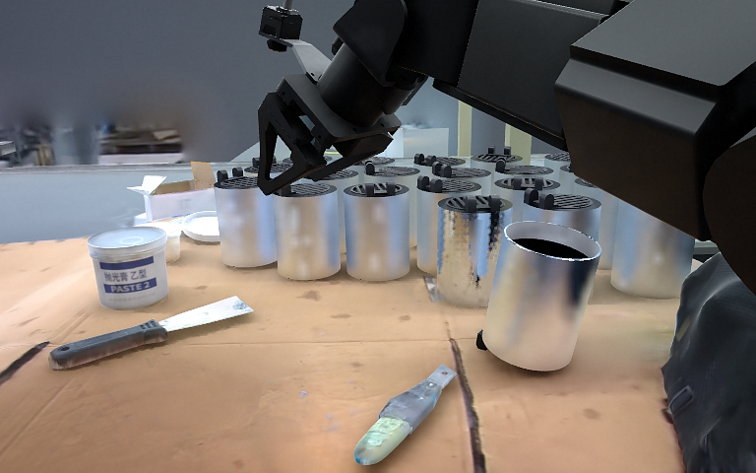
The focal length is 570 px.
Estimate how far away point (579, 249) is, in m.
0.517
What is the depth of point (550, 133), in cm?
29.8
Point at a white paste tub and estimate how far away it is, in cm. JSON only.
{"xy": [145, 284], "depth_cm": 64.4}
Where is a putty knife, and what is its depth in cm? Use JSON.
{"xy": [159, 330], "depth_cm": 56.8}
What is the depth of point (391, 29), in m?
0.381
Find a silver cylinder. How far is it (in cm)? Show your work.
Location: (297, 253)
Edges: (304, 183), (308, 279)
Apparent span = √((308 − 304)² + (279 − 183)²) = 96 px
True span ≈ 12.6 cm
Depth = focal length × true span ÷ apparent span = 570 × 12.6 ÷ 96 = 74.8 cm
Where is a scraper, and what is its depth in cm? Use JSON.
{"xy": [372, 444], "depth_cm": 39.6}
